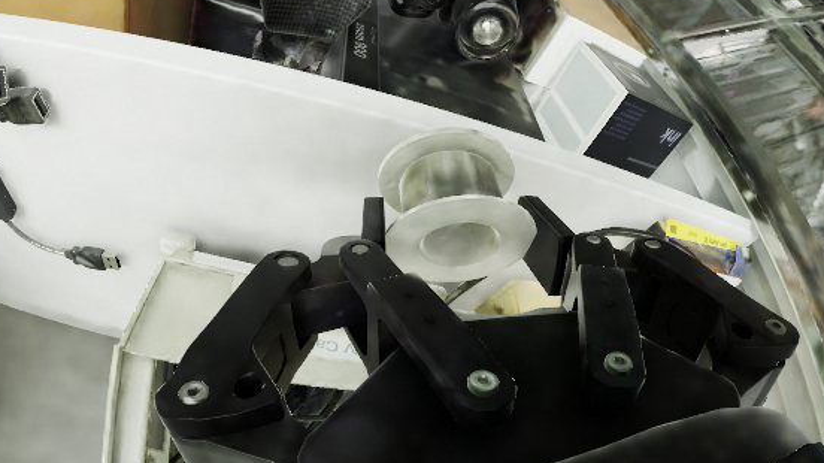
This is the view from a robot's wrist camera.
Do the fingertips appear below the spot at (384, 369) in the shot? No
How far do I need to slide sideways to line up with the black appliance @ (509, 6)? Right by 10.9 cm
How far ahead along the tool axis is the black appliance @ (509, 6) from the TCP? 28.6 cm
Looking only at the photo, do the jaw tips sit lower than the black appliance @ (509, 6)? Yes
